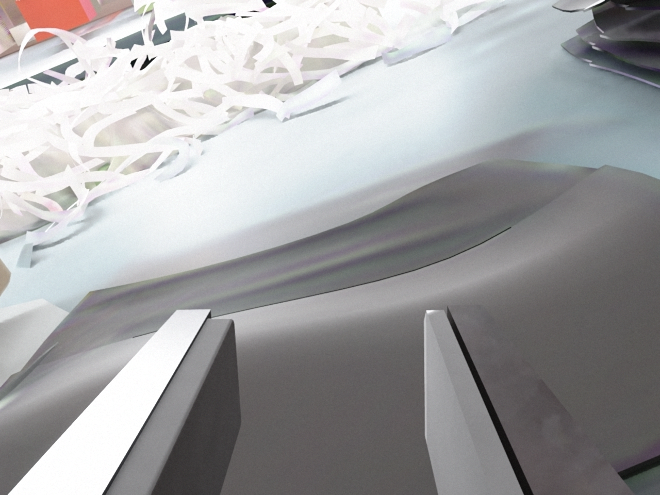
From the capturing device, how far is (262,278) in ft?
1.177

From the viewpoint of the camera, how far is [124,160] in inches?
25.92

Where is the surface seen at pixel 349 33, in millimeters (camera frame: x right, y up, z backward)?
(21, 230, -690)

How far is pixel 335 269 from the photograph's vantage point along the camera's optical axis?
0.343 metres

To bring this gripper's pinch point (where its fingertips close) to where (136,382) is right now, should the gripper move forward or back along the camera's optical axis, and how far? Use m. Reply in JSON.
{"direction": "back", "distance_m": 0.019}

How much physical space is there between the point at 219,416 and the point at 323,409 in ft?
0.531

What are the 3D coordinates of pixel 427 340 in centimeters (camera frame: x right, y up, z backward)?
(1.1, -1.0, -7.2)

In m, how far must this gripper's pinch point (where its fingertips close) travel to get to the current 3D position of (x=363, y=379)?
0.157

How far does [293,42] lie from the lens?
67.1cm

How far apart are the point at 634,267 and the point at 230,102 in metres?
0.537

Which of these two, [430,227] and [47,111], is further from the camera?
[47,111]

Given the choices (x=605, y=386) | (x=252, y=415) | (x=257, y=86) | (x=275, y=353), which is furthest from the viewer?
(x=257, y=86)

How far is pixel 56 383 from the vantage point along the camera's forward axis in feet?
0.986

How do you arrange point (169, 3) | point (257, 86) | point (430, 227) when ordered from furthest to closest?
point (169, 3) → point (257, 86) → point (430, 227)

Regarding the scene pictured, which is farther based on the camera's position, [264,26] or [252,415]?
[264,26]

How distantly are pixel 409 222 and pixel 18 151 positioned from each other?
0.435 m

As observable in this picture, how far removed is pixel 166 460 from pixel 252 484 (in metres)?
0.167

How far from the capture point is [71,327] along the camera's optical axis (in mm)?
361

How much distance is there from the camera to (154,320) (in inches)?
13.66

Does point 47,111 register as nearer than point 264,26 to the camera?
Yes

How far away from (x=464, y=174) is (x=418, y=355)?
177 millimetres

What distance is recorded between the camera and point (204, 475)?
59mm

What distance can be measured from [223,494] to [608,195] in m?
0.214

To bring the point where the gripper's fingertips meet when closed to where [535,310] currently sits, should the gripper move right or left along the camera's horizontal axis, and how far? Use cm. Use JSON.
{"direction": "right", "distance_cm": 7.5}

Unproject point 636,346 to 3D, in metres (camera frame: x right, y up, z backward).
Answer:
(0.097, -0.031, -0.202)

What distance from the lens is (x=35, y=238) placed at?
22.30 inches

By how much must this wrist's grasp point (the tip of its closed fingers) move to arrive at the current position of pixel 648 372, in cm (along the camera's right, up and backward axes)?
(9.5, -2.2, -11.4)
